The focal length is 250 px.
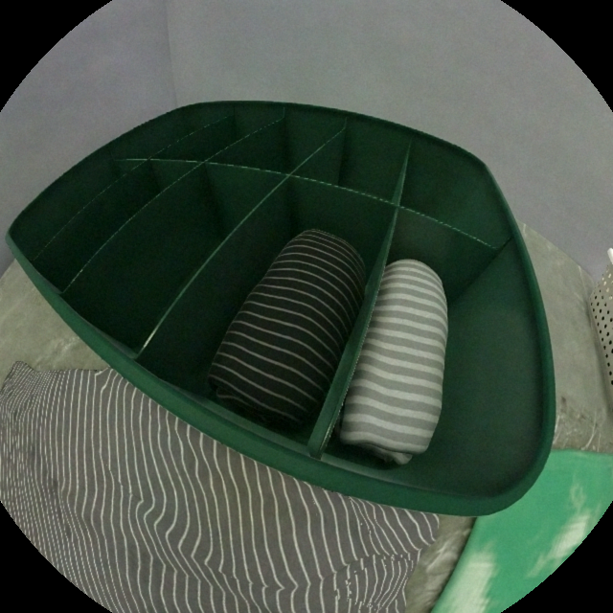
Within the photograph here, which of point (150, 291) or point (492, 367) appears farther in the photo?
point (150, 291)

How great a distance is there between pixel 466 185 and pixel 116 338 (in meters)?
0.28

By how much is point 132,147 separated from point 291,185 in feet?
0.61

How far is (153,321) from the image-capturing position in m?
0.14

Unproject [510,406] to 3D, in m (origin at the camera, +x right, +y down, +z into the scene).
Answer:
(0.070, 0.034, 0.061)

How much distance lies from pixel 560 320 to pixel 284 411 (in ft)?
0.98

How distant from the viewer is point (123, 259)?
102 mm

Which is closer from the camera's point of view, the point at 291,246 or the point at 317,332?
the point at 317,332

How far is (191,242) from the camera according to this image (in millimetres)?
152

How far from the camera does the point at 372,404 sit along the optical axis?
8.3cm

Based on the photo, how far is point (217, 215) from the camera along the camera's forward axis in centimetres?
16.8

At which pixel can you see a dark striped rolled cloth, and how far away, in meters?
(268,379), 0.088 meters

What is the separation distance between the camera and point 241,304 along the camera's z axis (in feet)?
0.41

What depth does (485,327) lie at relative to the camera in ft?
0.32

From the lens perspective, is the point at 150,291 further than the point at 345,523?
Yes

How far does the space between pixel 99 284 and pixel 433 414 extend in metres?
0.16

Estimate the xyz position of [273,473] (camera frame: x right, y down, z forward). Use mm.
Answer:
(-16, 79, 100)

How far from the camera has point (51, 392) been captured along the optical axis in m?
0.10
